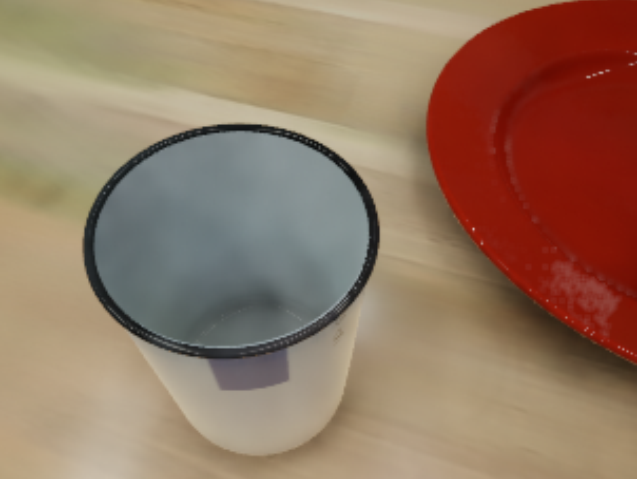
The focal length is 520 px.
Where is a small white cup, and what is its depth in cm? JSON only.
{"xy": [247, 243], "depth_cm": 19.2}
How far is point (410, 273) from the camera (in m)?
0.237
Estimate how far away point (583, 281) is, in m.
0.213
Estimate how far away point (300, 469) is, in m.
0.191
